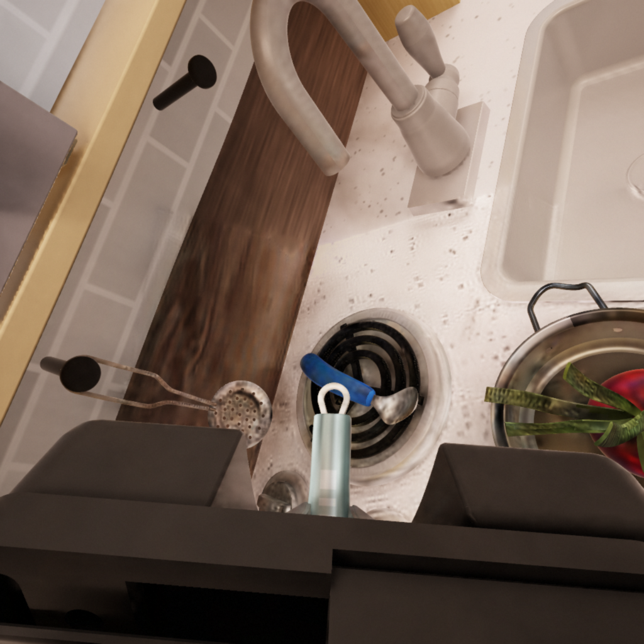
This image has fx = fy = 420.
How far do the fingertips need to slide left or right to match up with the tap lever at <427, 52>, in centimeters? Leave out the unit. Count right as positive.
+6.0

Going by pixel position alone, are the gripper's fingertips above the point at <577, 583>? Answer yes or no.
Yes.

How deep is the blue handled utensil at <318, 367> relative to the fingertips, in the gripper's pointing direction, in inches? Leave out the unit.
6.7

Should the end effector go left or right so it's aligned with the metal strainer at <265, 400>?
left

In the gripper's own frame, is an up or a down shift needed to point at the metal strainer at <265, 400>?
down

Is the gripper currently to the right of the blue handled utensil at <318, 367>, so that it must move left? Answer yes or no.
Yes.

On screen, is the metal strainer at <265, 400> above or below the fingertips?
Above.

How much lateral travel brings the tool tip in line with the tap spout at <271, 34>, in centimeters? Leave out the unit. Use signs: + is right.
-3.5

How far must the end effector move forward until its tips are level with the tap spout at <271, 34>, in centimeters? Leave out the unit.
13.7

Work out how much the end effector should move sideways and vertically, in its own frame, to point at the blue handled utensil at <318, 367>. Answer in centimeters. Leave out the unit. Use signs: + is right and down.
[-1.5, +4.5]

